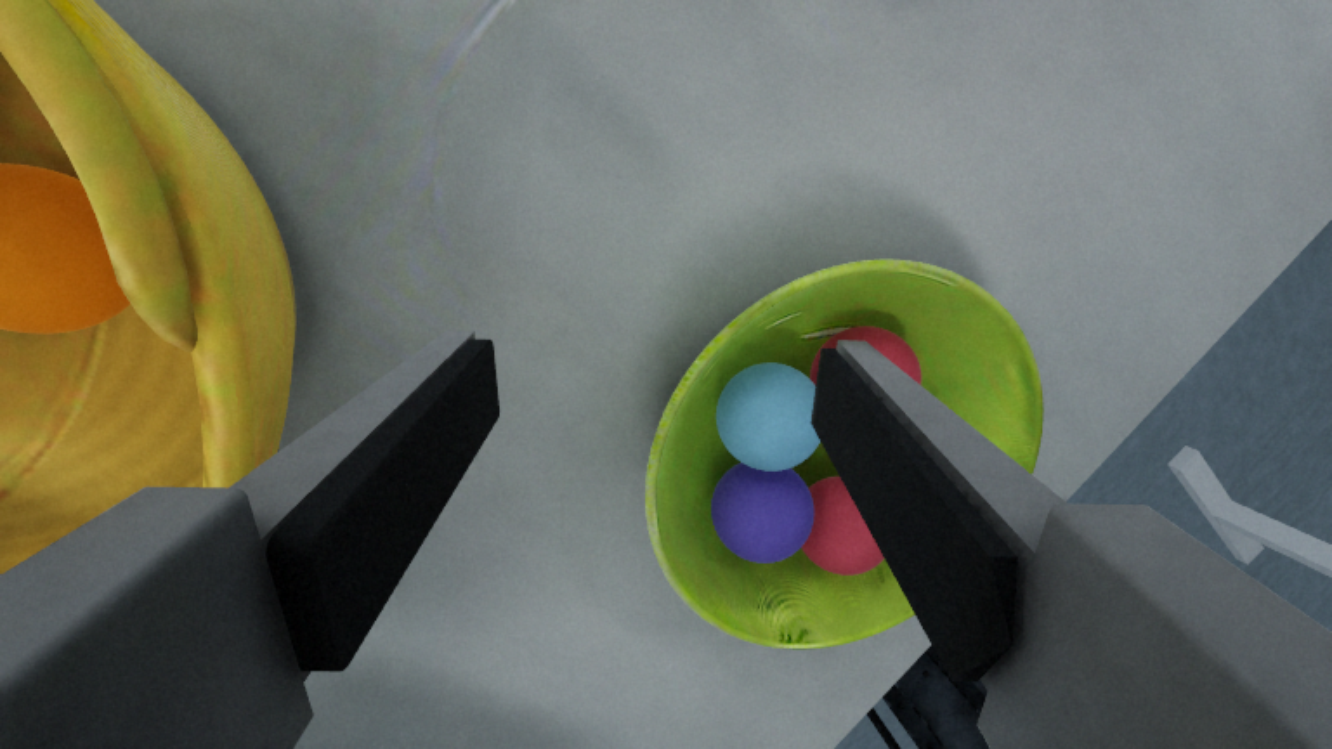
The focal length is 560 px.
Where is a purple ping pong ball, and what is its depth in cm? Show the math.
Location: (769, 517)
Endpoints: (711, 509), (813, 519)
Size in pixels = √((813 − 711)² + (519 − 509)²) = 102 px
Physical size ≈ 3.8 cm
Depth = focal length × physical size / size in pixels = 560 × 3.8 / 102 = 20.9 cm
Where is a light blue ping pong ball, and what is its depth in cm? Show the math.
Location: (744, 420)
Endpoints: (761, 364), (772, 471)
Size in pixels = √((772 − 761)² + (471 − 364)²) = 108 px
Physical size ≈ 3.8 cm
Depth = focal length × physical size / size in pixels = 560 × 3.8 / 108 = 19.7 cm
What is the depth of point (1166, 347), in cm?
28.4
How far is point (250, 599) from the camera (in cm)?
3.7
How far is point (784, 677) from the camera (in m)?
0.289
